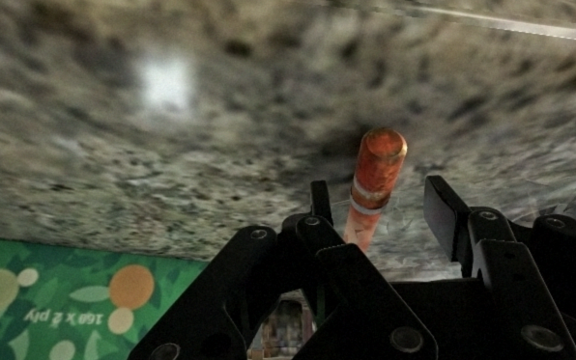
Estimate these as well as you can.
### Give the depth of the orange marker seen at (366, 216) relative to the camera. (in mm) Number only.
178

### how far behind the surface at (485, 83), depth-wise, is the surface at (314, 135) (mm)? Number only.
27

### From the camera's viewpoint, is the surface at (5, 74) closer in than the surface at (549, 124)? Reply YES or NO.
YES

